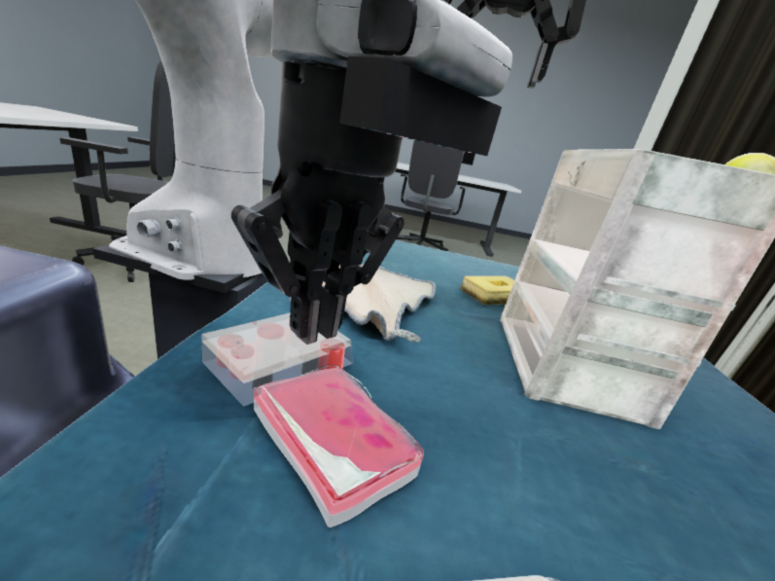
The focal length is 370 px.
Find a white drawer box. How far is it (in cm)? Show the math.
Pixel: (581, 322)
Edge pixels: (593, 412), (688, 157)
Size in the image = √((688 − 593)² + (412 − 157)²) = 272 px
Actual size ≈ 24.5 cm
Depth = focal length × actual size / size in the image = 370 × 24.5 / 272 = 33.3 cm
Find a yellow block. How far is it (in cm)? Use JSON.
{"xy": [471, 286], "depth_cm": 65.8}
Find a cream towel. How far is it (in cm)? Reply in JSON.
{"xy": [375, 302], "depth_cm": 50.1}
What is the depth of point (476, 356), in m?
0.465
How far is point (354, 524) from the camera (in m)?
0.236
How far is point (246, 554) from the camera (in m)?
0.209
